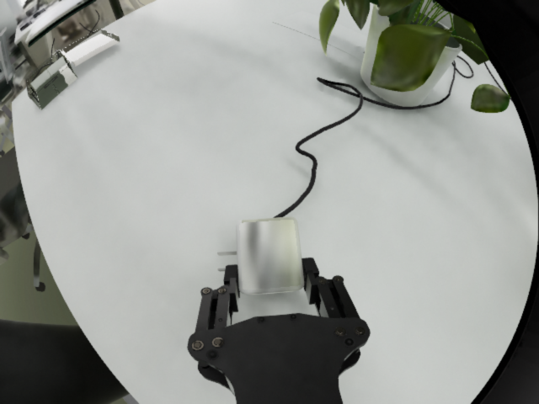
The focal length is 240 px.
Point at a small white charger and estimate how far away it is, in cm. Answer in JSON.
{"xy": [270, 246], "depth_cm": 16.8}
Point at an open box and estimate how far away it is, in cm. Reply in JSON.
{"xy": [36, 85], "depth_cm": 35.5}
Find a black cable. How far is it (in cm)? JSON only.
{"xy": [314, 159], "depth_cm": 23.1}
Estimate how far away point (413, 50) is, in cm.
17.0
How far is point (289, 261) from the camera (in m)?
0.164
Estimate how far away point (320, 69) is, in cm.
34.1
